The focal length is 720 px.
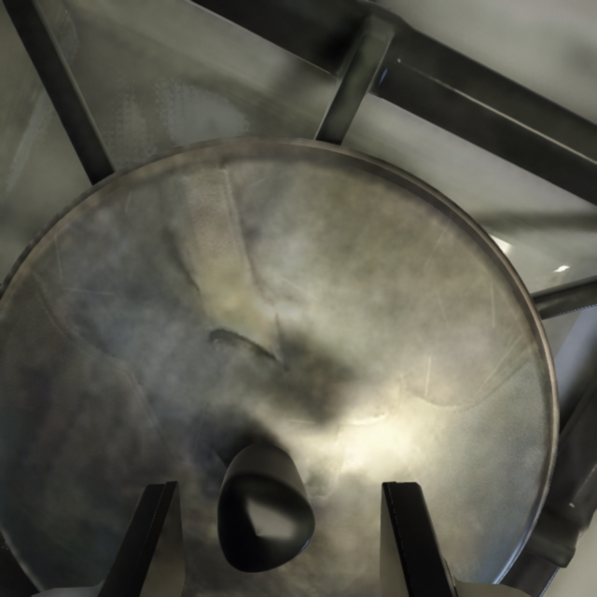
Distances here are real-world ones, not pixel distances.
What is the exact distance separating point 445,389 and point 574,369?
0.09 m

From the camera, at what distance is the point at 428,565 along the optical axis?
10.7 cm

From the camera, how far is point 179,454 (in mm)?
180

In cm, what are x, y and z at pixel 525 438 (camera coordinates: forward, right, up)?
(18.8, 5.9, -3.7)

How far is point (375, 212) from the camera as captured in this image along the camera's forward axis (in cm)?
17.5

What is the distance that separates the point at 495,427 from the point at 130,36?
0.541 feet

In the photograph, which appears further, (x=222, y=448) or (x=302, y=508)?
(x=222, y=448)

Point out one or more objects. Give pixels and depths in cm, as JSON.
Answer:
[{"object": "grate", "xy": [562, 161], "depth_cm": 21.0}]

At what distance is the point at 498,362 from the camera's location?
18.2cm

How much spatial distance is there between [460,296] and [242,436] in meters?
0.06

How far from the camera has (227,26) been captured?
21.5 centimetres

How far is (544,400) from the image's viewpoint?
0.19 meters

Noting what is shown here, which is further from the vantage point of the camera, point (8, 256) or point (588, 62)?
point (8, 256)

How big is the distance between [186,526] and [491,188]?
0.463 feet

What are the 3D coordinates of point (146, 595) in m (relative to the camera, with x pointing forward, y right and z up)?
(0.106, -0.022, -0.044)

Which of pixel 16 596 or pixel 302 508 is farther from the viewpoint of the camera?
pixel 16 596

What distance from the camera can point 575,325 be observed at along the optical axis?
0.813 feet

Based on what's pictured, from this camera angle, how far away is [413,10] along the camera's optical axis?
207mm
